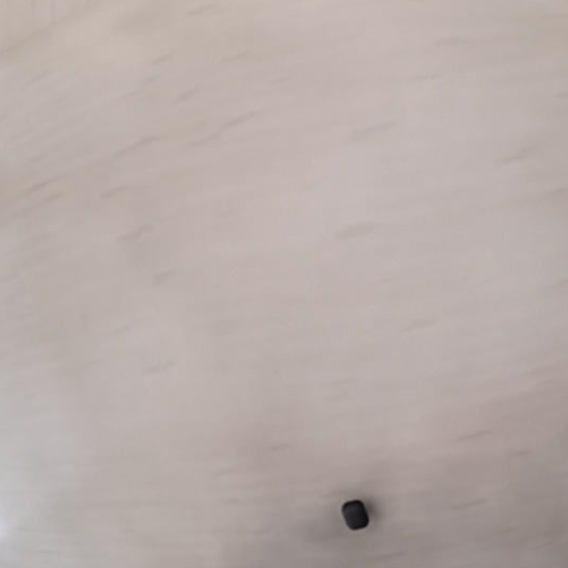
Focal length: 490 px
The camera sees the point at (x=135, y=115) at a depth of 11 centimetres.
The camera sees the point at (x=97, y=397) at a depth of 13 centimetres.
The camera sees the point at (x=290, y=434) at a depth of 12 centimetres.
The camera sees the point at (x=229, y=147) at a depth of 11 centimetres.
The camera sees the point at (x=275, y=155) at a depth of 11 centimetres.
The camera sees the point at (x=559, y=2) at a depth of 9 centimetres.
